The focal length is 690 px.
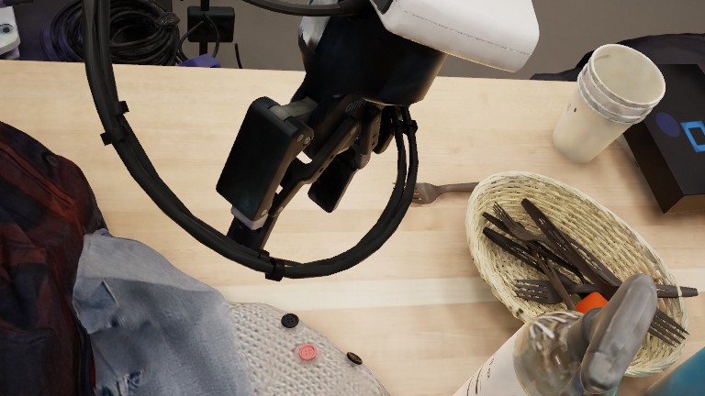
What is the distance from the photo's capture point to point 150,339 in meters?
0.533

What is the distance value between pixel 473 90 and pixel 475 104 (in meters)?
0.022

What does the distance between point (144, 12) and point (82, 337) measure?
539mm

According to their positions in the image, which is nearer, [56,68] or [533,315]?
[533,315]

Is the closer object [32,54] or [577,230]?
[577,230]

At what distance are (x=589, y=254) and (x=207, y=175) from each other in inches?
14.87

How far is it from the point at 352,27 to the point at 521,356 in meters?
0.236

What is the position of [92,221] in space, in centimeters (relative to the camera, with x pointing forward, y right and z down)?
(54.4, -20.6, 1.9)

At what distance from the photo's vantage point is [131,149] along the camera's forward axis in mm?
234

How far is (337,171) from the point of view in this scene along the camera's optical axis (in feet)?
1.454

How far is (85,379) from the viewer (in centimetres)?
45.9

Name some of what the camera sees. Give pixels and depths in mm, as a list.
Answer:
- dark utensil (495, 221): 666 mm

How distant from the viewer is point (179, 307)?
21.76 inches

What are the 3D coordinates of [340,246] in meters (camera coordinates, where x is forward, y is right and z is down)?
(0.657, -0.012, 0.046)

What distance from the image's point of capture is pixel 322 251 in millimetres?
650

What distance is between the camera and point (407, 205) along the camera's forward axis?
33.4 cm

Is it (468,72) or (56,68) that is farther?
(468,72)

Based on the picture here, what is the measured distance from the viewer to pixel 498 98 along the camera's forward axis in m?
0.805
